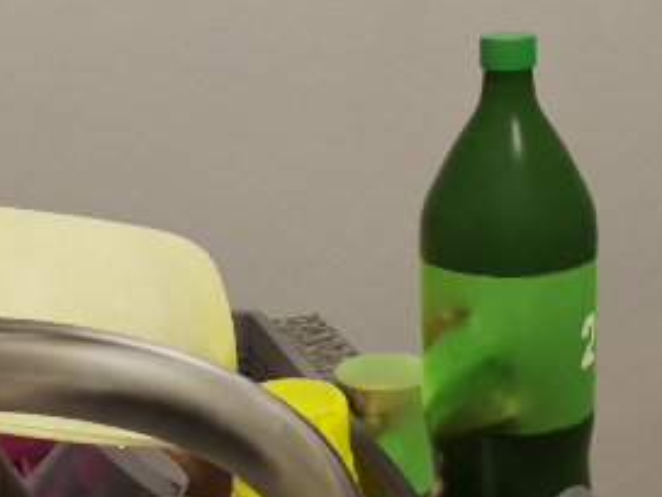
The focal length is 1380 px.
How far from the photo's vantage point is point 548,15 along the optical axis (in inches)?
86.84

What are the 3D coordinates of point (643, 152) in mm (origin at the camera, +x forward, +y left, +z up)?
(2329, -523, 160)

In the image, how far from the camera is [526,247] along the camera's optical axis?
71.6cm

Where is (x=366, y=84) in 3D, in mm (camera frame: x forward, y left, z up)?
(2133, -54, 252)

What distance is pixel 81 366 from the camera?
28.9 centimetres

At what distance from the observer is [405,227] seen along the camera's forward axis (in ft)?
7.280

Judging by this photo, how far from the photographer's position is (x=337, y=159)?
84.61 inches

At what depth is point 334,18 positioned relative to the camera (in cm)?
208.9

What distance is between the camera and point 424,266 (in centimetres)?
75.4

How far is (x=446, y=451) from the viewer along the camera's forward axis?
771mm

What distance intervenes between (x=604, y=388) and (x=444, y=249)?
176.5 cm

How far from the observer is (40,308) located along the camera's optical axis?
2.301ft

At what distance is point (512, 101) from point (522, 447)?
0.611 ft

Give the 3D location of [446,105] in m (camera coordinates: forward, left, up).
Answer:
(2.187, -0.182, 0.224)
